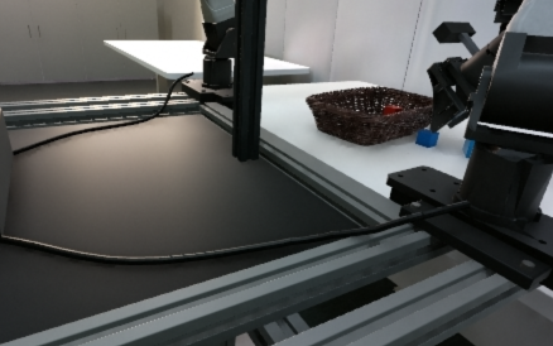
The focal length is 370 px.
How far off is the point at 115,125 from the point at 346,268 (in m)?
0.502

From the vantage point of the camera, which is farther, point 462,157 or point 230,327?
point 462,157

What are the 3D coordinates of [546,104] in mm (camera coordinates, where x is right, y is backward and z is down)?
(209, -297, -53)

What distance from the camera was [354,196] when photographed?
39.9 cm

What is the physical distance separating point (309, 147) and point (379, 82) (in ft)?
2.703

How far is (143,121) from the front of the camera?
663 millimetres

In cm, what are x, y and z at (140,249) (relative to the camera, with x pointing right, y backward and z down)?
(-12.2, -32.2, 6.8)

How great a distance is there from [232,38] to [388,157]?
0.384 meters

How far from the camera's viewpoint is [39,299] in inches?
10.13

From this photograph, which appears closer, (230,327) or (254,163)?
(230,327)

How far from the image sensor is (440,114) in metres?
0.701

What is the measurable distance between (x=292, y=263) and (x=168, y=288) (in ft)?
0.322

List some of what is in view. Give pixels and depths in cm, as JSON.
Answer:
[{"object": "dark brown woven basket", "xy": [331, 114], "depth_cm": 74.8}]

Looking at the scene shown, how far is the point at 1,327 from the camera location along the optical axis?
233 mm

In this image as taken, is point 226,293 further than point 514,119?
No

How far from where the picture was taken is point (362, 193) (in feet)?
1.326

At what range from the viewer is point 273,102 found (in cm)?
104.1

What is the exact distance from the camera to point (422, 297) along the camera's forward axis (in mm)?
263
